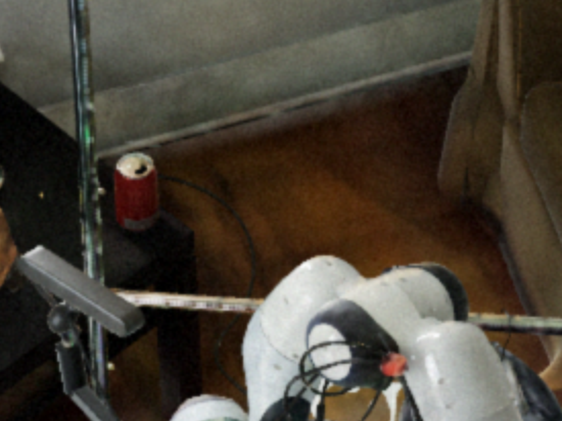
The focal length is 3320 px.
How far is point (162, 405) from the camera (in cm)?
552.4
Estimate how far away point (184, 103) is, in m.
5.86
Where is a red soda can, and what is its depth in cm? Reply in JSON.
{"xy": [135, 217], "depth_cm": 516.9}
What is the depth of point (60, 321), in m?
3.95
